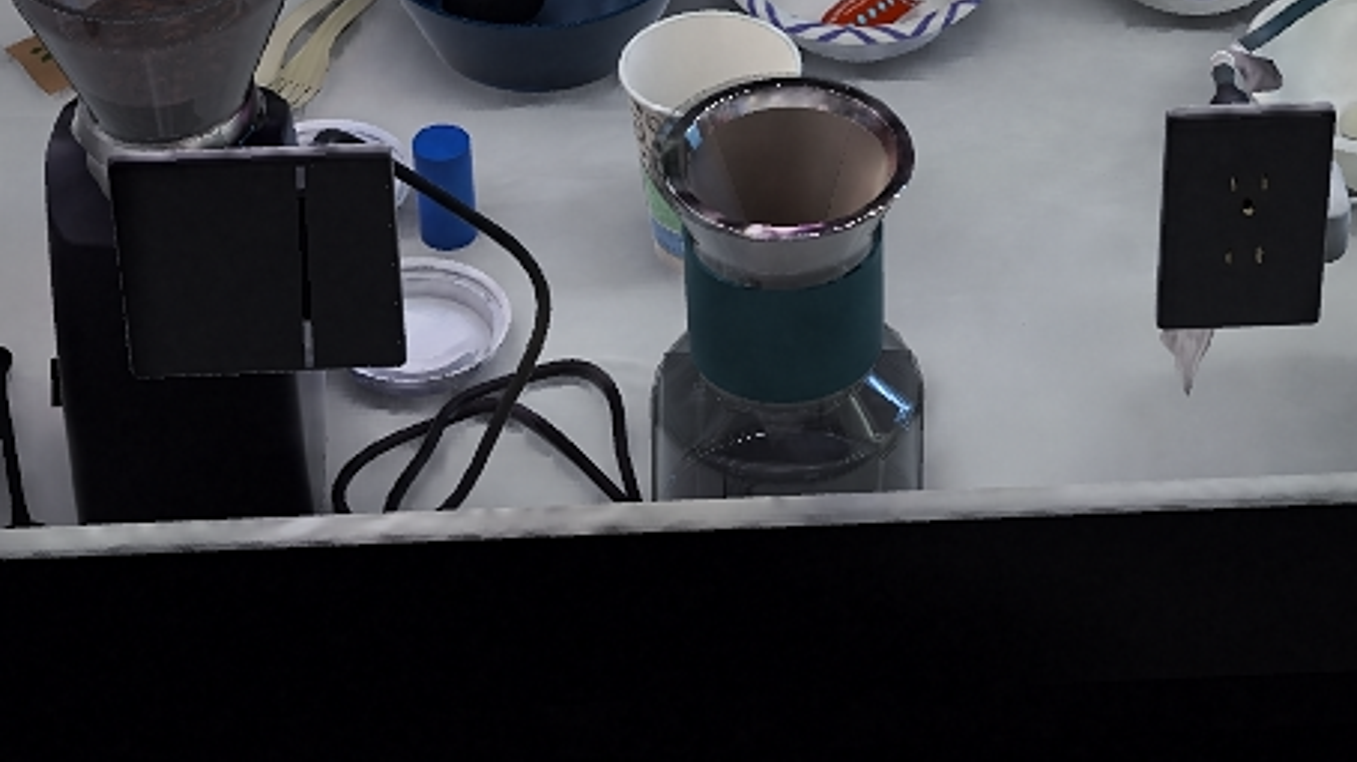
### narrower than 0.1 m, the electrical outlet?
yep

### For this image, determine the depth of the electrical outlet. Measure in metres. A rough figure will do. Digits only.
1.9

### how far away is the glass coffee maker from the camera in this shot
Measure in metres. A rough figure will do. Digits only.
2.0

